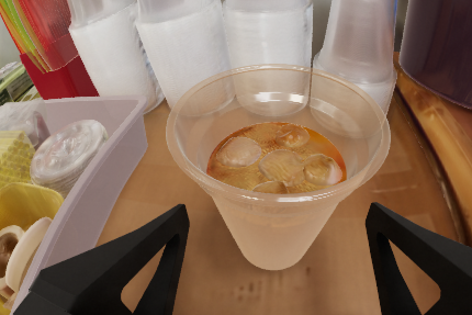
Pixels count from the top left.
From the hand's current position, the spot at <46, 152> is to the left.
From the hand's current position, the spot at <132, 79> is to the left.
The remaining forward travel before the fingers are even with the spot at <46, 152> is 7 centimeters.
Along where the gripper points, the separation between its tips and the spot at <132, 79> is 16 centimeters.
